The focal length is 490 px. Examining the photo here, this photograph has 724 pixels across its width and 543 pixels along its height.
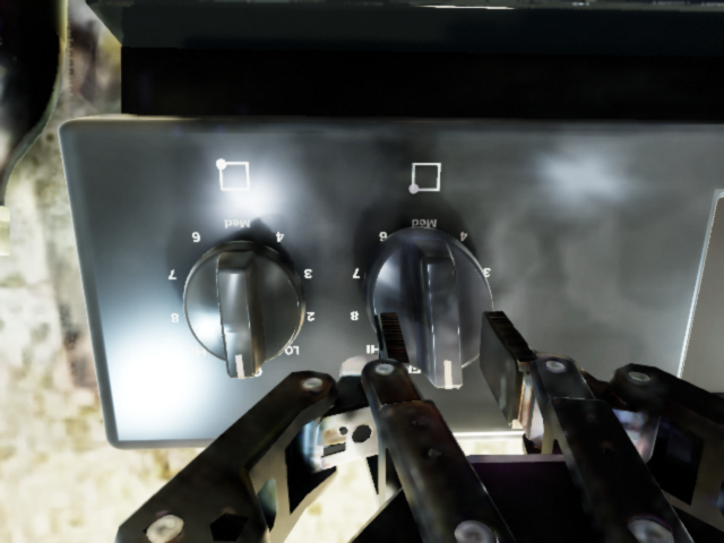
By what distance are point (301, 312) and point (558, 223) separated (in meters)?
0.109

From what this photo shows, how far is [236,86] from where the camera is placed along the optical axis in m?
0.246

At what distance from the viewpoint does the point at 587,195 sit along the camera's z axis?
7.62 inches

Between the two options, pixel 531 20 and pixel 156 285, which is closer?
pixel 156 285

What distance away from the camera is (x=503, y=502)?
0.084 metres

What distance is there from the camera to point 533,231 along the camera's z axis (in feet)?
0.644

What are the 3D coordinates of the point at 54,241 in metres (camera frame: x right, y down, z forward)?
(-0.181, -0.018, 0.288)

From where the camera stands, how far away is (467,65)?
0.253 metres

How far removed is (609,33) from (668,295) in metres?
0.129

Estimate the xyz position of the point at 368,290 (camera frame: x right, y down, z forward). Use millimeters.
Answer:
(2, 7, 190)

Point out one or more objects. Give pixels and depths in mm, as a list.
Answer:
- stove knob [259,303]: 184 mm

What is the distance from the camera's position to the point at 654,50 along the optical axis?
0.253 metres

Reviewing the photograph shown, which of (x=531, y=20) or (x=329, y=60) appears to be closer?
(x=531, y=20)

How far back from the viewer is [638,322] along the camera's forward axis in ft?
0.689

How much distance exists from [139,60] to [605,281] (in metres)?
0.242

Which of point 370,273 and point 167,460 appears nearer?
point 370,273

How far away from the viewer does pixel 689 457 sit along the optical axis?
11.4 cm

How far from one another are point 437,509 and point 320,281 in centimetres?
13.1
